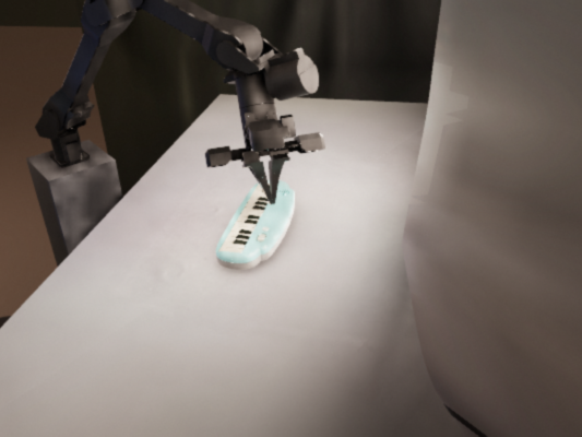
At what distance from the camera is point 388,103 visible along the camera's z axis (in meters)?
1.431

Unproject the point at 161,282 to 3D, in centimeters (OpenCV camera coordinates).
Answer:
(-18.8, 9.2, 85.5)

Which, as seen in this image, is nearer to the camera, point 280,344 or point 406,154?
point 280,344

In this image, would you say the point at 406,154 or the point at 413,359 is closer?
the point at 413,359

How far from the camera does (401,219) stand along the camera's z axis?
0.982m

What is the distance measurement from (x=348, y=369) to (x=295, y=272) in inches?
7.96

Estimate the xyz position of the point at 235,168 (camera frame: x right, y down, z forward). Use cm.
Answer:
(-10.9, -9.7, 116.0)

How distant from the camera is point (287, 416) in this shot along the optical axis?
644 millimetres

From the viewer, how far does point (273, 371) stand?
2.298ft

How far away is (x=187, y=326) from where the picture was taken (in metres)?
0.773

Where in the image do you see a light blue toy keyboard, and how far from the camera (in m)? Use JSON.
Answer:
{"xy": [252, 228], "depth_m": 0.928}

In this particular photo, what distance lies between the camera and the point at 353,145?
123.2 centimetres

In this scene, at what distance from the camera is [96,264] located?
0.897 m

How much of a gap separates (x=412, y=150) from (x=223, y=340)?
2.076ft

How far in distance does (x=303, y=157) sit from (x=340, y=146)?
0.090 metres

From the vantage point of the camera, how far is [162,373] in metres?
0.703

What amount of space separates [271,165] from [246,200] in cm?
10.2

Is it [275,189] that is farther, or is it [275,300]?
[275,189]
